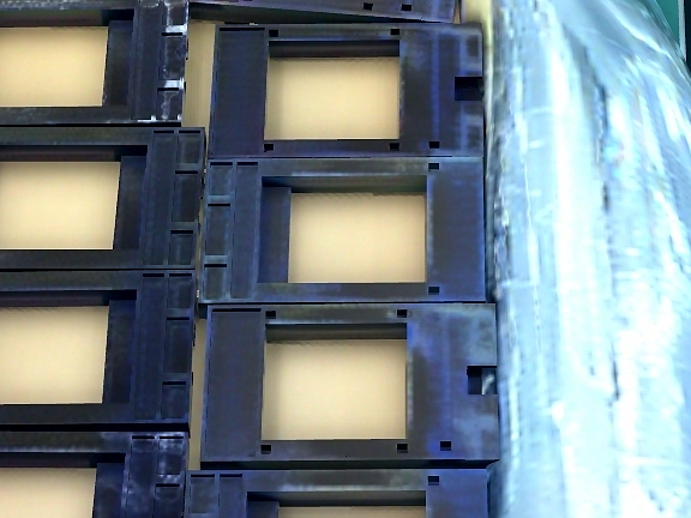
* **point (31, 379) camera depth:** 808 mm.
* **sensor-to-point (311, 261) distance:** 830 mm.
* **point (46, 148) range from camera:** 850 mm.
